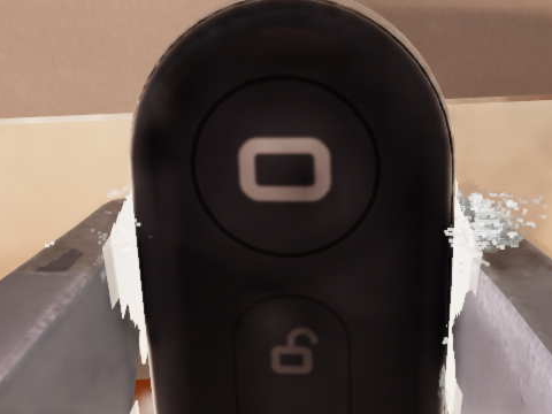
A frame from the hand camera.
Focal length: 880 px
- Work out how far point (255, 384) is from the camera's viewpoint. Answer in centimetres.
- That's 10 cm.
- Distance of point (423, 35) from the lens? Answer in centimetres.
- The depth is 18 cm.
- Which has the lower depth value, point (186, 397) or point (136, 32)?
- I'd say point (186, 397).
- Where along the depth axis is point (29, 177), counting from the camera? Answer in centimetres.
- Looks like 17 cm.
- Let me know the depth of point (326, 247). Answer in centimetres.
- The camera is 9 cm from point (326, 247).
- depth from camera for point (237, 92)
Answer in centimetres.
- It's about 9 cm away.
